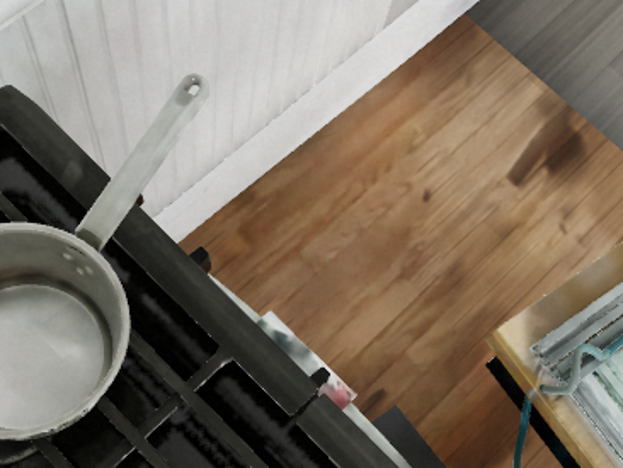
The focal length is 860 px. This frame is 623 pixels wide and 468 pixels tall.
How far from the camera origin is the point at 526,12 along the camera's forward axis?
2.033 m

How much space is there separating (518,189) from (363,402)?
581 millimetres

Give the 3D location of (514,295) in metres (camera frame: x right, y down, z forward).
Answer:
(0.417, 0.126, 1.773)

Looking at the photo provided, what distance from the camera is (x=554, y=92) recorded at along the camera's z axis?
1.962m

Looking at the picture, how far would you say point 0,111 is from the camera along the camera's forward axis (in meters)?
0.715

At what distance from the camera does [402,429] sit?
4.931 ft

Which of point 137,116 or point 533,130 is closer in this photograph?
point 137,116

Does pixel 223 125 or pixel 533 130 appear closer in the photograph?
pixel 223 125

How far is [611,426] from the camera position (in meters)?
0.765

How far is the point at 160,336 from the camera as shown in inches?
27.89

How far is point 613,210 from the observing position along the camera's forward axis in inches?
73.75

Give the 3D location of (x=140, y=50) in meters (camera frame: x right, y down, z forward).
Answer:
(-0.210, -0.225, 1.058)

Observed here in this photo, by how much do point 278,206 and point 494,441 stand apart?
0.634 meters

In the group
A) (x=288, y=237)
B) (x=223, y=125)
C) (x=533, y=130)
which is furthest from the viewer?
(x=533, y=130)

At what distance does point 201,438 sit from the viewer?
0.701 metres

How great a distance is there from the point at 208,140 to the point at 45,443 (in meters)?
0.880

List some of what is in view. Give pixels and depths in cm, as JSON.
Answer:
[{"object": "empty silver pot", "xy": [9, 359], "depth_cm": 63.8}, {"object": "grate", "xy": [295, 383], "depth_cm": 66.7}]

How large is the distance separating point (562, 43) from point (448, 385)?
2.832 ft
